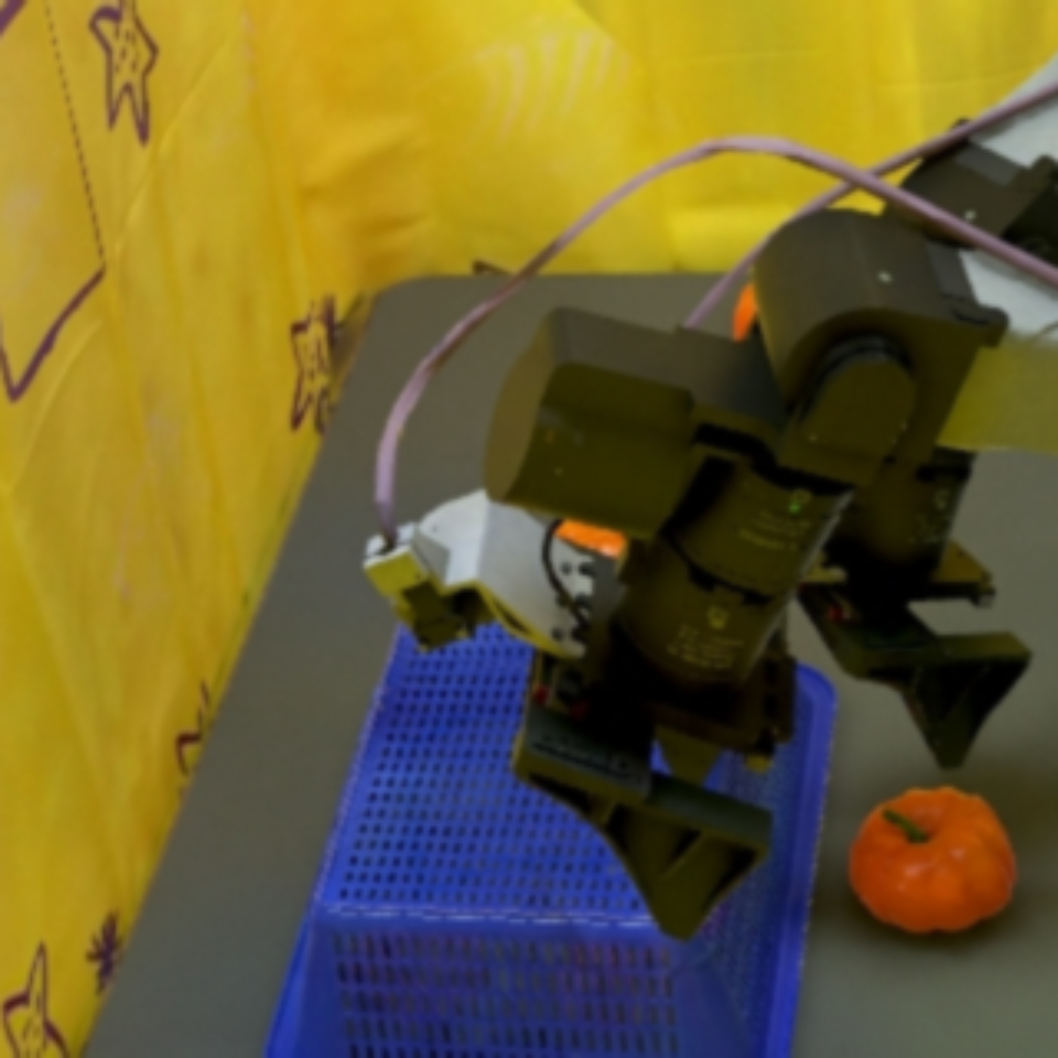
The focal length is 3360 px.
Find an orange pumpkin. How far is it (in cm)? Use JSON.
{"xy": [910, 861], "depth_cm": 167.3}
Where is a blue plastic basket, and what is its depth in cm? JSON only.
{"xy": [745, 990], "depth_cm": 163.9}
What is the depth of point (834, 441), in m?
1.153
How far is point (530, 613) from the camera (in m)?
1.251
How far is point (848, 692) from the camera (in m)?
1.849
